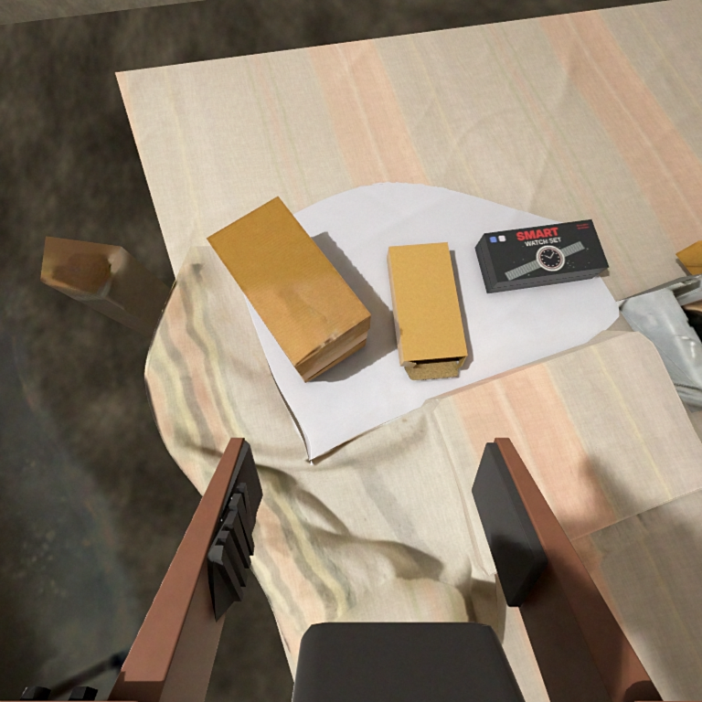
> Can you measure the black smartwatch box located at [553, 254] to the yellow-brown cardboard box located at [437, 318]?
227 mm.
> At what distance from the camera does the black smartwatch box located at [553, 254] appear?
586 mm.
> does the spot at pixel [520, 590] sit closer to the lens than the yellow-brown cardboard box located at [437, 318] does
Yes.
